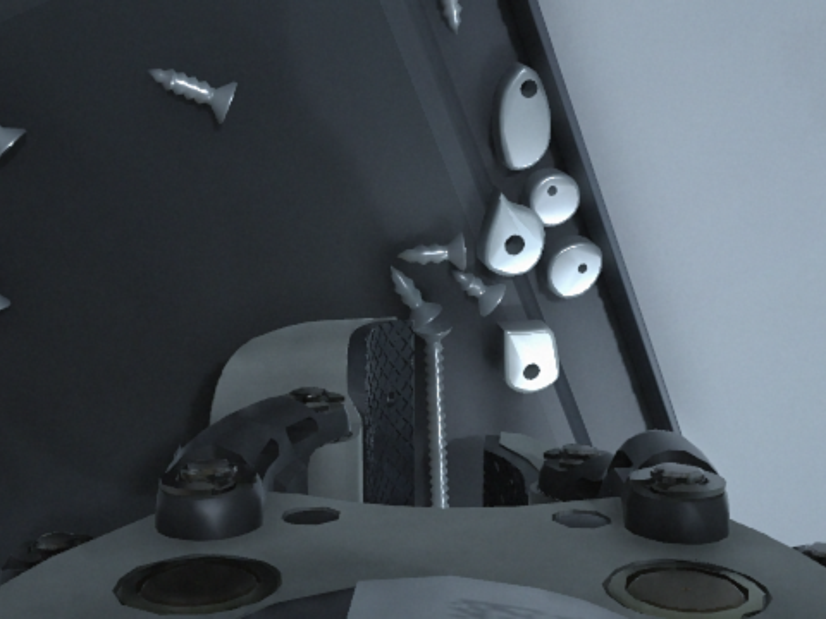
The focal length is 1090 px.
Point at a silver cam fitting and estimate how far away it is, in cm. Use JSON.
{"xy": [513, 121], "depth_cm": 17.5}
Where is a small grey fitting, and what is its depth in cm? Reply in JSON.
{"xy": [539, 356], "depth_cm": 18.7}
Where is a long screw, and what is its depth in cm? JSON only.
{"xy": [429, 334], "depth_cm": 17.9}
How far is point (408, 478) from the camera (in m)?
0.165
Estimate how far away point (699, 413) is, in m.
0.219
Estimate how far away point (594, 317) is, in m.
0.199
